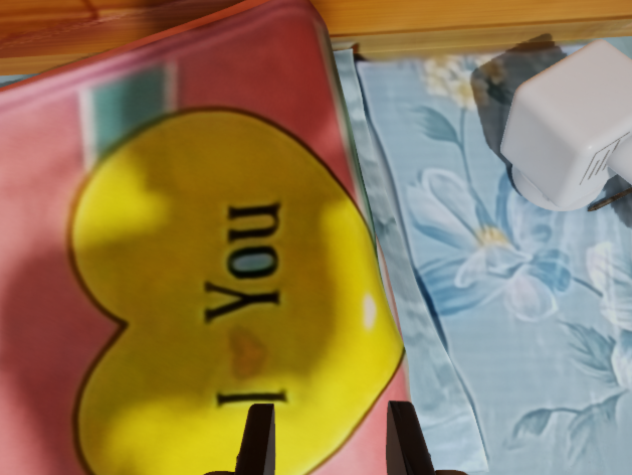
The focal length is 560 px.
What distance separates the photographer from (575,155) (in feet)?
1.437

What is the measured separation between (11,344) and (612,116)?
47.6 cm

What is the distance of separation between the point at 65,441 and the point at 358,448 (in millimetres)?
204

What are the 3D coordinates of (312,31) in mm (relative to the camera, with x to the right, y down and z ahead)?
(-2, -159, 429)

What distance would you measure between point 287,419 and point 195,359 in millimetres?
79

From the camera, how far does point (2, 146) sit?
0.404m

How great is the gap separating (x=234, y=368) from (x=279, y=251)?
0.300 feet

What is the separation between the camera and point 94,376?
1.281 feet

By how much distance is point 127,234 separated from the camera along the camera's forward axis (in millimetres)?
407

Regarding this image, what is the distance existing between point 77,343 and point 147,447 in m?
0.092

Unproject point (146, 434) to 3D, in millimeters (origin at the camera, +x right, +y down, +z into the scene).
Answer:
(-124, 143, 406)

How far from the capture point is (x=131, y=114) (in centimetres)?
40.6

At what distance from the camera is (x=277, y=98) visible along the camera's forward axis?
40.1 cm

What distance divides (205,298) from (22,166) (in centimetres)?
16.4

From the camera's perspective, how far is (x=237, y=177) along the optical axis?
0.395 metres

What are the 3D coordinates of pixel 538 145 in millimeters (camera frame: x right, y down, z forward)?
(190, -79, 474)

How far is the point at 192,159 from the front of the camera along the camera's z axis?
1.318 ft

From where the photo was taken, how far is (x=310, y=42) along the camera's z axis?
1.392 ft
